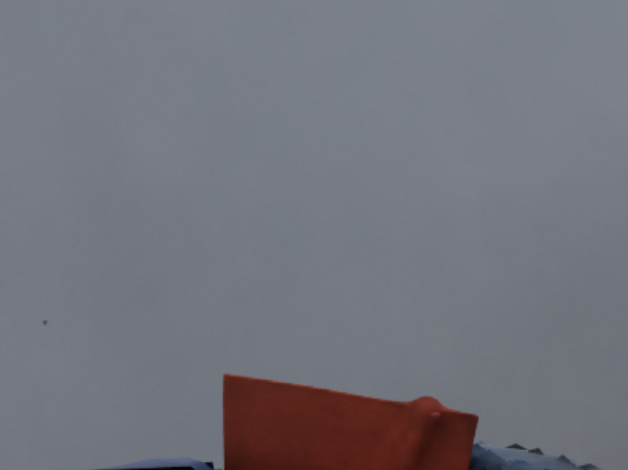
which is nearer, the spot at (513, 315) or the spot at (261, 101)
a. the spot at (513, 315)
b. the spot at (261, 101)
b. the spot at (261, 101)
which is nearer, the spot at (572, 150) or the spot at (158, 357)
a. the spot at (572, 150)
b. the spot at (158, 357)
b. the spot at (158, 357)
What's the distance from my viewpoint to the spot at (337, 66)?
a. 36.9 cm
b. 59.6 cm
b. 59.6 cm
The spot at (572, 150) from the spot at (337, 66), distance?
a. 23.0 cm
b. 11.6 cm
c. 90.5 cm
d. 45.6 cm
a. 23.0 cm
